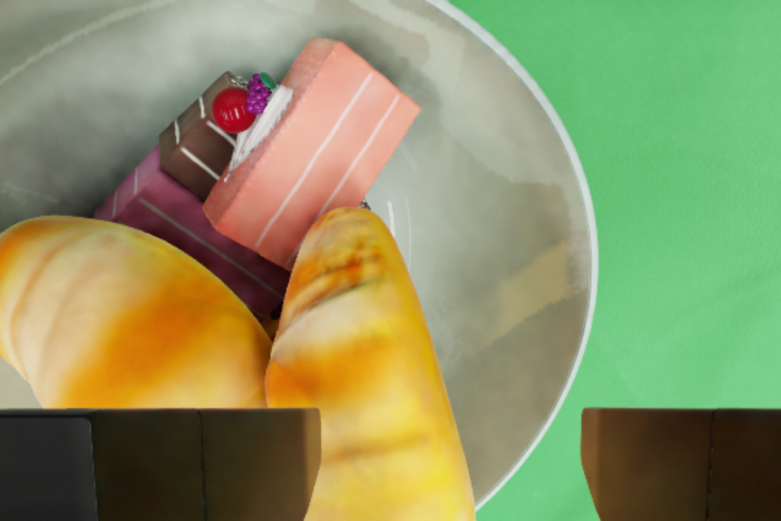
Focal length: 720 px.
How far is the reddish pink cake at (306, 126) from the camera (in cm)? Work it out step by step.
Actual size ≈ 6.4 cm
Opposite edges: (219, 231), (363, 59)
Apparent size = √((363 − 219)² + (231 − 59)²) = 224 px
Depth = focal length × actual size / apparent size = 720 × 6.4 / 224 = 20.6 cm
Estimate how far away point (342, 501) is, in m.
0.160
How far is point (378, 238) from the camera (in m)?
0.183
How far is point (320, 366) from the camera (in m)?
0.162
